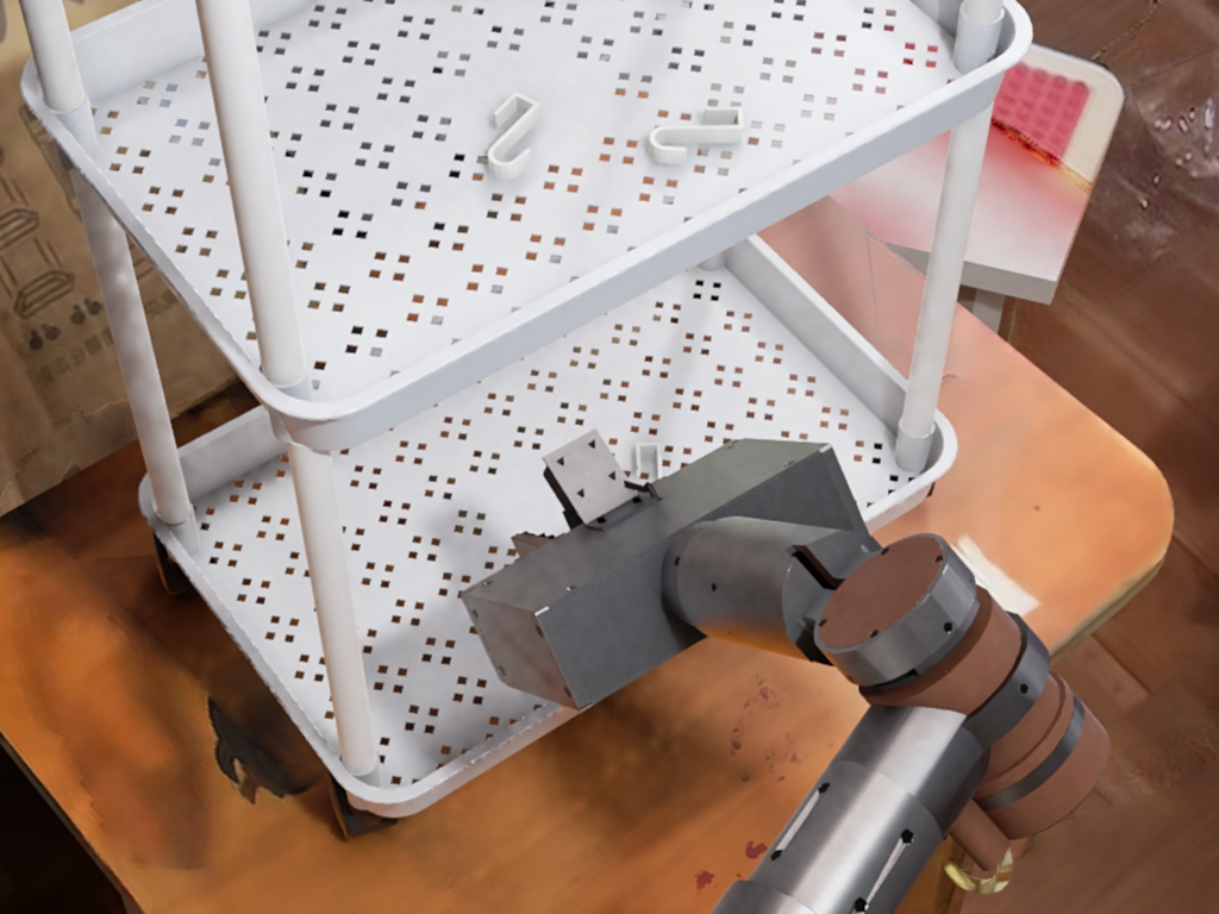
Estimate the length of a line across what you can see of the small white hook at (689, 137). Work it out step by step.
Physical size ~ 4.2 cm
Endpoints: (650, 152), (742, 117)
Apparent size = sqrt((742 - 650)**2 + (152 - 117)**2) = 98 px
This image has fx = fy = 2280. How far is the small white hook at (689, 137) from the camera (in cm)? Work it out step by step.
Distance = focal length * physical size / apparent size = 2280 * 4.2 / 98 = 97.7 cm
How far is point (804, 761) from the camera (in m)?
1.134
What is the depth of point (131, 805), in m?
1.117
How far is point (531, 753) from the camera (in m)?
1.136
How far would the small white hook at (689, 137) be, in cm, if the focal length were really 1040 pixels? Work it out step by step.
Distance = focal length * physical size / apparent size = 1040 * 4.2 / 98 = 44.6 cm
